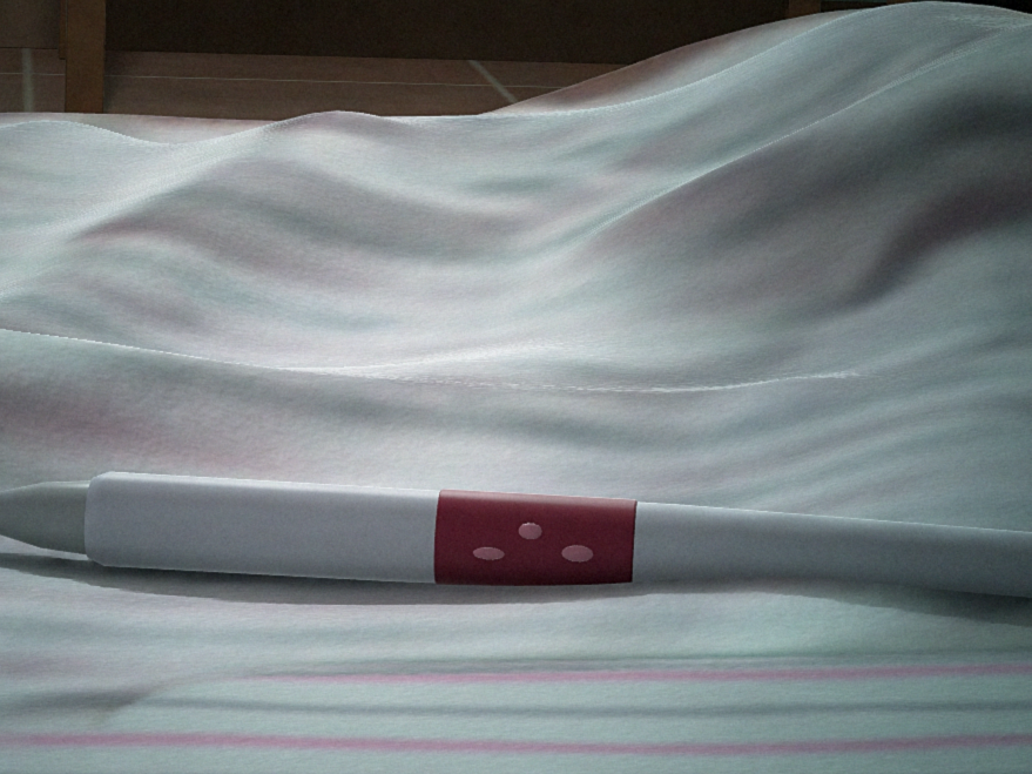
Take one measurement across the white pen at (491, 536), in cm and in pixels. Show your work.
True size ≈ 1.2 cm
Endpoints: (489, 586), (493, 491)
Size in pixels = sqrt((493 - 489)^2 + (586 - 491)^2) = 95 px
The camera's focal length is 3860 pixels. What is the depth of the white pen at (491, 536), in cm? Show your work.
Depth = focal length * true size / size in pixels = 3860 * 1.2 / 95 = 48.8 cm
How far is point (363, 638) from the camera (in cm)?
44.5
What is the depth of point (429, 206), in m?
0.66
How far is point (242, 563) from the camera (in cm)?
46.9
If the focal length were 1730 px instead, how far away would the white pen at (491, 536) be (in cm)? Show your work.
Depth = focal length * true size / size in pixels = 1730 * 1.2 / 95 = 21.9 cm
